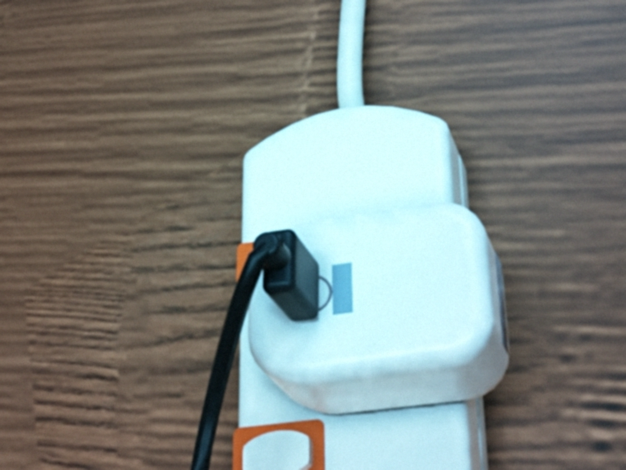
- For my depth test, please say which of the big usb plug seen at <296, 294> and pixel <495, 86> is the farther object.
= pixel <495, 86>
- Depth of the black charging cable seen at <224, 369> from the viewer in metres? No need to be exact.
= 0.28
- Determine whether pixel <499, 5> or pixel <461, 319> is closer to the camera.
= pixel <461, 319>
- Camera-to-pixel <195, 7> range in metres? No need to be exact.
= 0.43
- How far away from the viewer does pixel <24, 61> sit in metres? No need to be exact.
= 0.44
